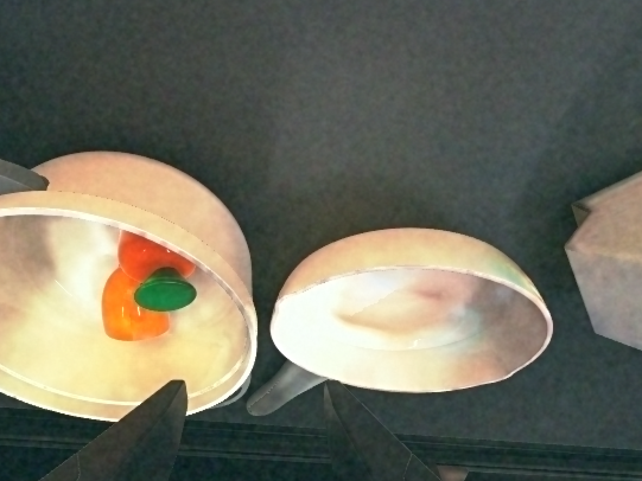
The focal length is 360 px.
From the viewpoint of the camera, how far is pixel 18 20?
0.107m

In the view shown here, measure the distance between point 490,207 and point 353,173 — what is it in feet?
0.221

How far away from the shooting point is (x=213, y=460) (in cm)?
27.8

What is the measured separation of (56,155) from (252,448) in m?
0.241

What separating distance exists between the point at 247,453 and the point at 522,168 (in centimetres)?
27.0

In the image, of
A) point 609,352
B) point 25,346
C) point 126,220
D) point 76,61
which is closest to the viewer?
point 126,220

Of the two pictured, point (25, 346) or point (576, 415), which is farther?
point (576, 415)

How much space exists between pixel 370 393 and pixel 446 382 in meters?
0.080

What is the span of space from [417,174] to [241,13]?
3.59 inches

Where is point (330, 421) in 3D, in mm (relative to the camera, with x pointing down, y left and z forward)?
(48, -2, 96)

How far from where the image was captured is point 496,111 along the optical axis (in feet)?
0.484

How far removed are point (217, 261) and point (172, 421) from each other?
4.6 centimetres

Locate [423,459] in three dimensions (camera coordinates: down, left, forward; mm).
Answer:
(178, -80, 300)

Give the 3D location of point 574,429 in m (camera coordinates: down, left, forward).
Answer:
(0.160, -0.210, 0.328)

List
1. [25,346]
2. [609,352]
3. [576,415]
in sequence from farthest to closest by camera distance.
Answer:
[576,415], [609,352], [25,346]

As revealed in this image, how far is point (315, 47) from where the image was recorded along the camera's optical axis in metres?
0.125

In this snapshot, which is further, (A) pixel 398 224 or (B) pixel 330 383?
(A) pixel 398 224

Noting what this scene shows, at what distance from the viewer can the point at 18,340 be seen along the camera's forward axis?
142 millimetres

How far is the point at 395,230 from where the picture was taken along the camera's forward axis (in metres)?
0.141

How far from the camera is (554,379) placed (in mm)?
274

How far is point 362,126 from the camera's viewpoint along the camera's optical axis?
14.4 cm

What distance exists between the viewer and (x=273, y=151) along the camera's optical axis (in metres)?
0.145

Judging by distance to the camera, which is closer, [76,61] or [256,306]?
[76,61]
